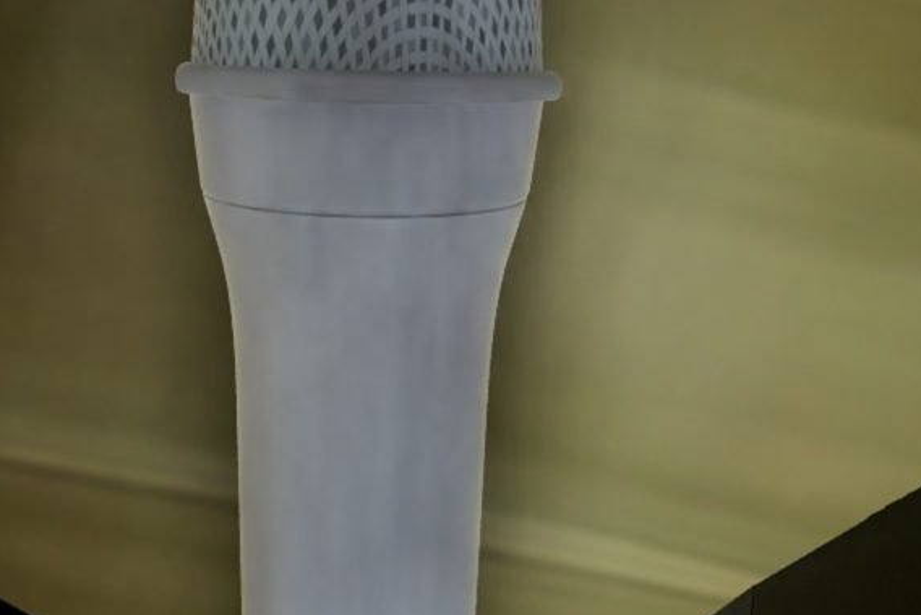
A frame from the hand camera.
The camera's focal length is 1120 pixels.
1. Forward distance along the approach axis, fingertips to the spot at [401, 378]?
Approx. 1.4 in
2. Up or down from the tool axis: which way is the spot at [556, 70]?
Up
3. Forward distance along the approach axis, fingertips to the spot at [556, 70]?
Approx. 3.2 in
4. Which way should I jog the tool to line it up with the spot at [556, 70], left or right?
Right
